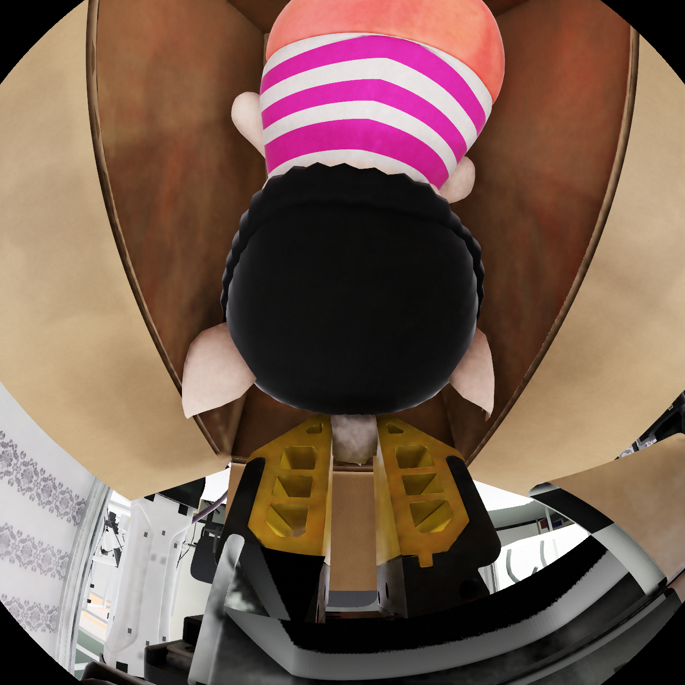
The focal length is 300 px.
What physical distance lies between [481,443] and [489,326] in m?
0.06

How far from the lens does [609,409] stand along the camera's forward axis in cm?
7.8

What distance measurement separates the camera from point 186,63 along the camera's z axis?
61 mm

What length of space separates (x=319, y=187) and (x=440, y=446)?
0.09 meters

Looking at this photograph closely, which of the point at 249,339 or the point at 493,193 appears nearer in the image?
the point at 249,339

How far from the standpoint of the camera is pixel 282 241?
0.08 meters

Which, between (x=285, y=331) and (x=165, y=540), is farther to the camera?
(x=165, y=540)

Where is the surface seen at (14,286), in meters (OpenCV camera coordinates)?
(-0.091, -0.016, 0.044)

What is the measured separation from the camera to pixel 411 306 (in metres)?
0.08

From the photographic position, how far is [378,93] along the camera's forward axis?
5.7 centimetres

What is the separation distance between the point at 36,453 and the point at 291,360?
595 millimetres

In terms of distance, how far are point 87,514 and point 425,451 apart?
0.73m

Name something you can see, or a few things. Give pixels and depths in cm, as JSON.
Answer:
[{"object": "plush doll", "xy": [333, 119], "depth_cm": 6.4}]

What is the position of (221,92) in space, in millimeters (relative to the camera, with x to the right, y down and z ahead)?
(-56, -115, 94)

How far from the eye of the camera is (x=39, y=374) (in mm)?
61

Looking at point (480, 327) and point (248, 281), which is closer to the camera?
point (248, 281)

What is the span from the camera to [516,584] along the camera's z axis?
1.0 centimetres

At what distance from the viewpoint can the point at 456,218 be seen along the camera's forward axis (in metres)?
0.09
